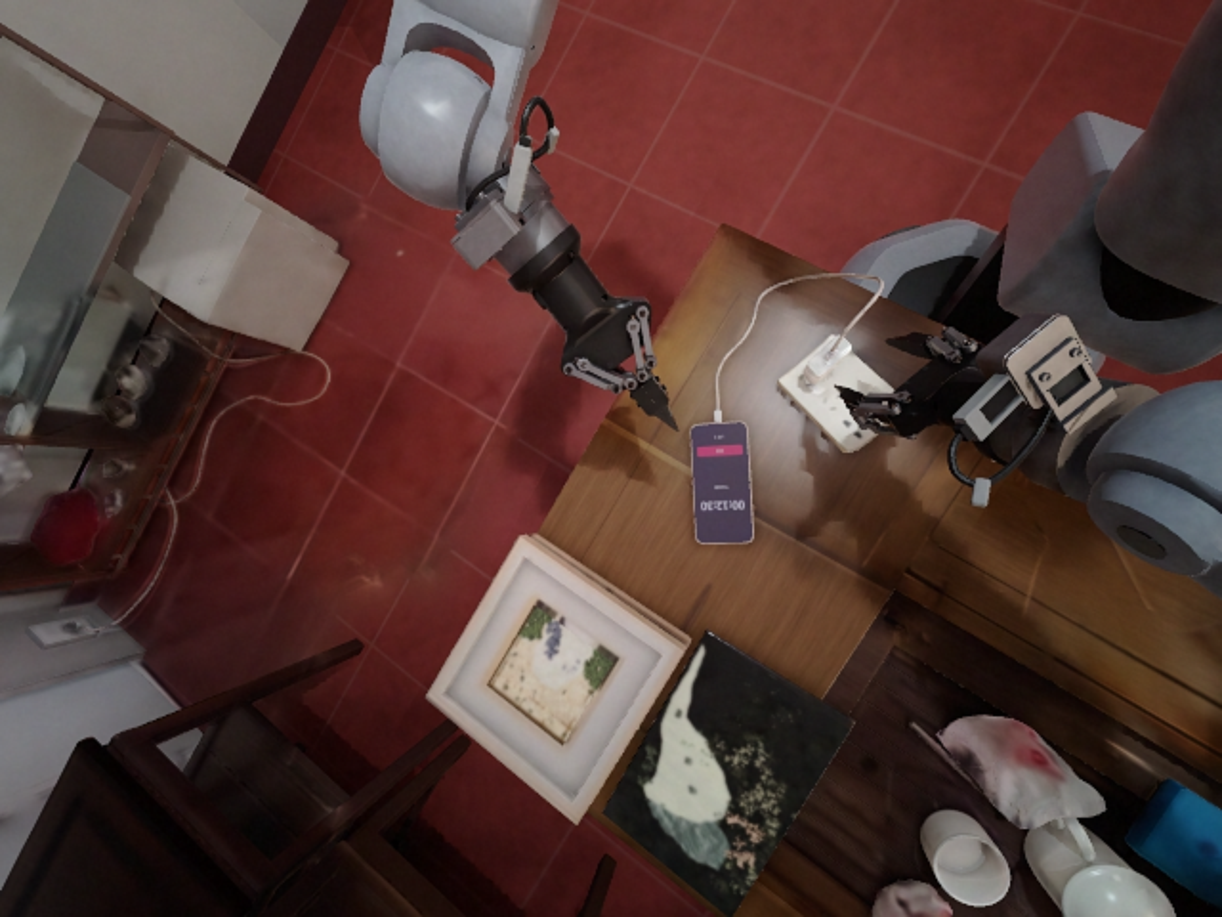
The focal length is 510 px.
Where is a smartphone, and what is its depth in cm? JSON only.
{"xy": [732, 484], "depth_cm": 67.1}
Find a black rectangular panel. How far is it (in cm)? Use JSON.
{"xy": [760, 749], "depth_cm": 63.8}
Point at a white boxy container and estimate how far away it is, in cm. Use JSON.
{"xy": [188, 224], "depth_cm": 144.2}
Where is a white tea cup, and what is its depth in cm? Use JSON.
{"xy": [949, 830], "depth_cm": 59.9}
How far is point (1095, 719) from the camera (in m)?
0.60
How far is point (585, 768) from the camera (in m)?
0.66
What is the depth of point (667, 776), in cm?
66.4
